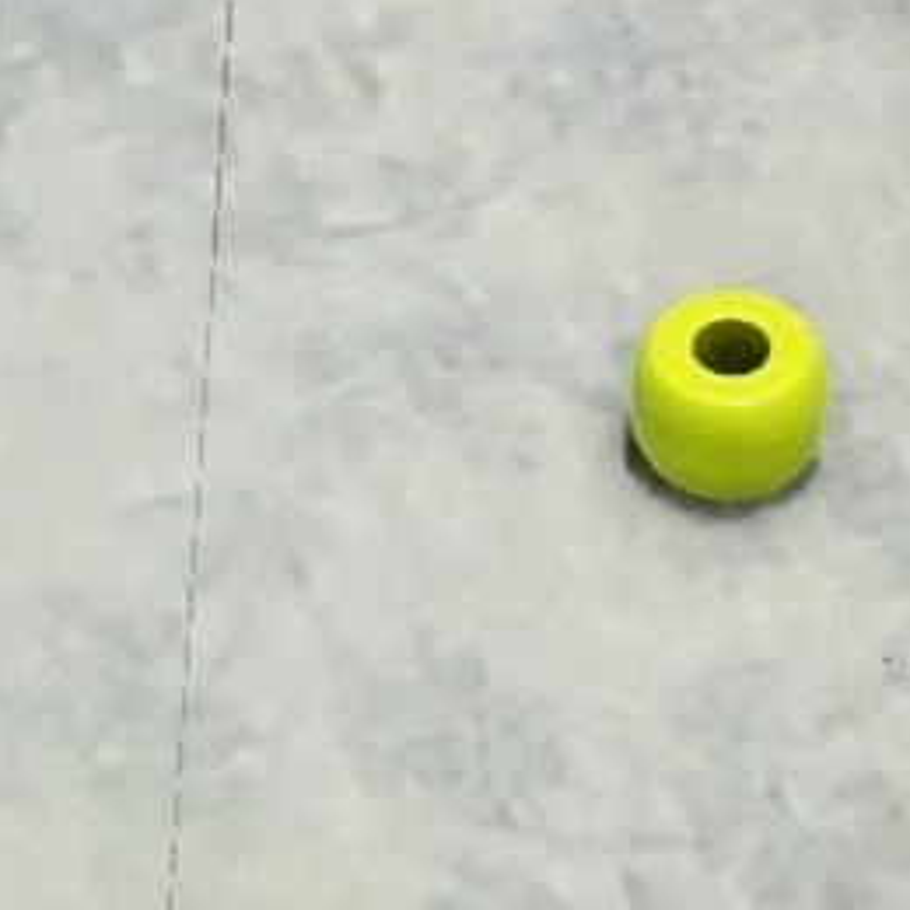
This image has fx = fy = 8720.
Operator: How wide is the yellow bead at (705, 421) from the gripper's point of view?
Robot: 0.03 m
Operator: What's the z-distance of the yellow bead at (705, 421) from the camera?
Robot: 1.25 m
